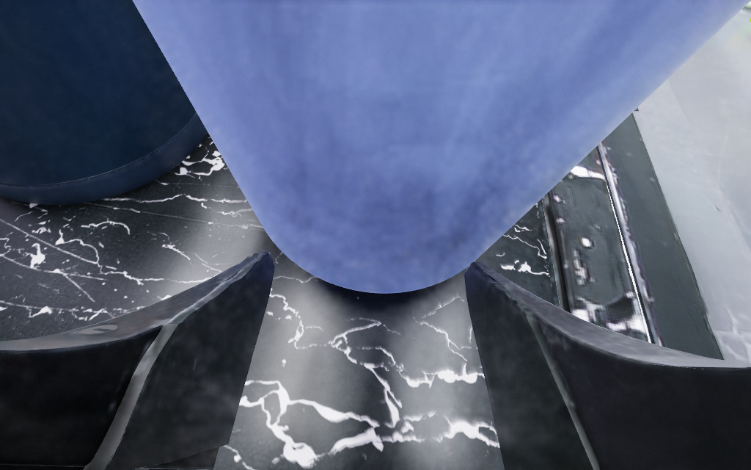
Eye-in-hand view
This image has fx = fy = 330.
**Question:** How far are the tips of the gripper jaws from the spot at pixel [337, 252]?
**Answer:** 3.5 centimeters

**Question:** Closer to the jaws, the spot at pixel [103, 141] or is it the spot at pixel [688, 251]?
**Answer:** the spot at pixel [103, 141]

